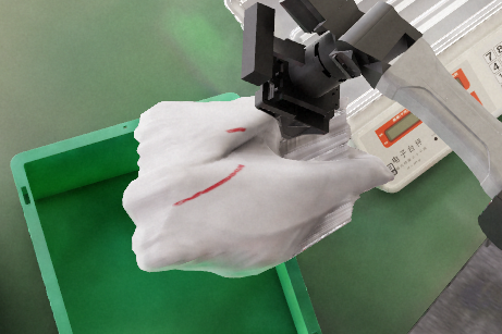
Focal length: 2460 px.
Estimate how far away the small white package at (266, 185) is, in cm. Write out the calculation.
Physical size: about 32.6 cm
Opposite edges: (124, 194), (394, 177)
Size in the image = sqrt((394 - 124)^2 + (194 - 177)^2) = 271 px
Depth = focal length * physical size / size in the image = 2460 * 32.6 / 271 = 295.9 cm
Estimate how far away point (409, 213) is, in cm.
308.9
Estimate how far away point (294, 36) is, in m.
3.105
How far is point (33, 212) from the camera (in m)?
2.954
